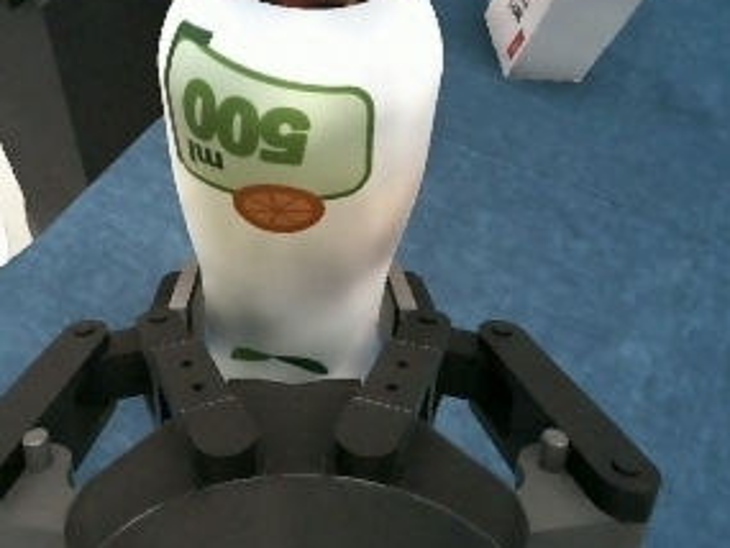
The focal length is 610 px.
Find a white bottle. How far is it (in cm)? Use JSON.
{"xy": [295, 201], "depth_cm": 12.8}
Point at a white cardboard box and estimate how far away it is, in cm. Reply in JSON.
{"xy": [549, 6], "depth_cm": 36.3}
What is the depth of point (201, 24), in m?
0.119
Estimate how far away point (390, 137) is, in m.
0.124
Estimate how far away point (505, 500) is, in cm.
10.9
